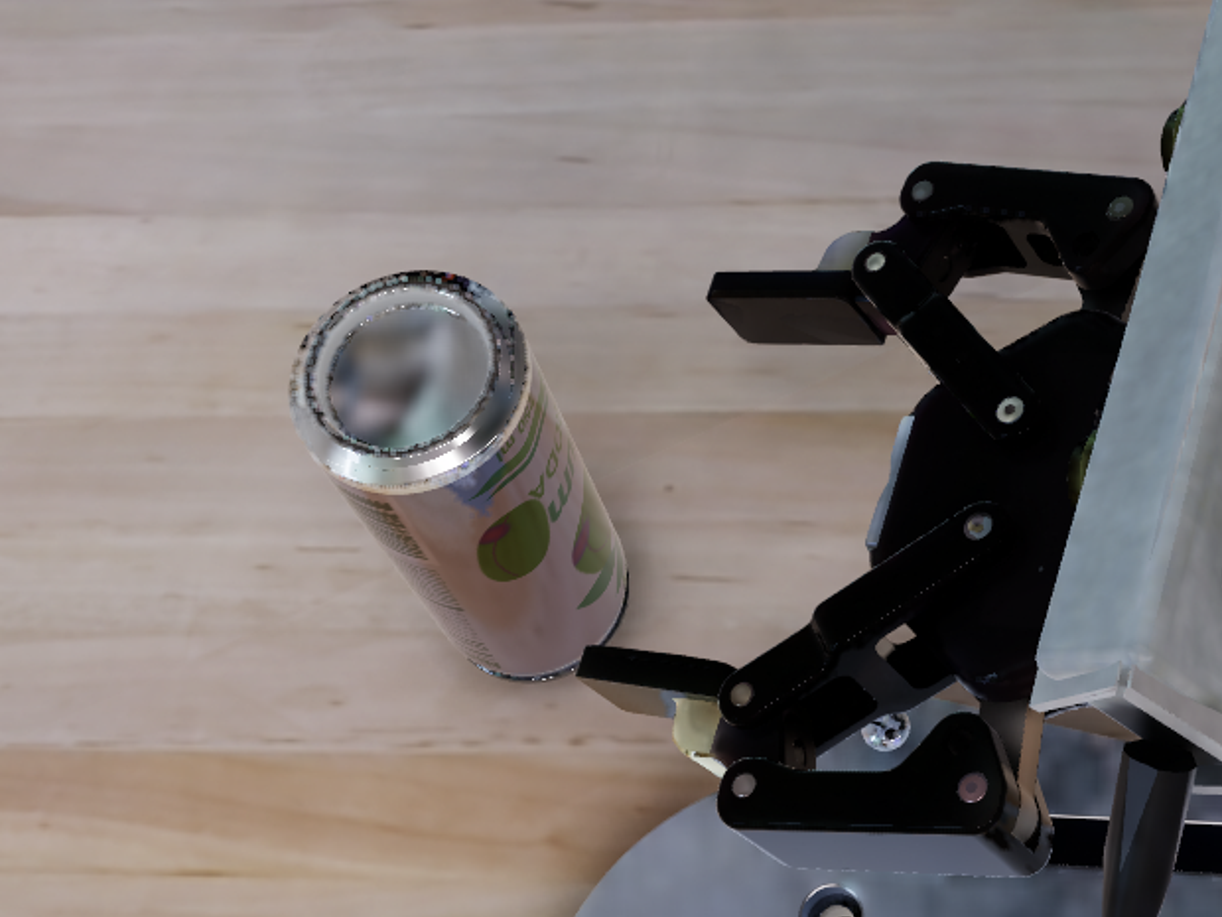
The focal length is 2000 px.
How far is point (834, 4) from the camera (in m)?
0.626
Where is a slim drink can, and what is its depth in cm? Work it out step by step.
Position in the image: (381, 423)
Endpoints: (378, 544), (559, 409)
Apparent span = sqrt((559 - 378)^2 + (544 - 409)^2) = 226 px
Physical span ≈ 5.1 cm
Depth = focal length * physical span / apparent span = 2000 * 5.1 / 226 = 45.1 cm
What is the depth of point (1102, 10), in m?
0.614
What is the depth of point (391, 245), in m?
0.604
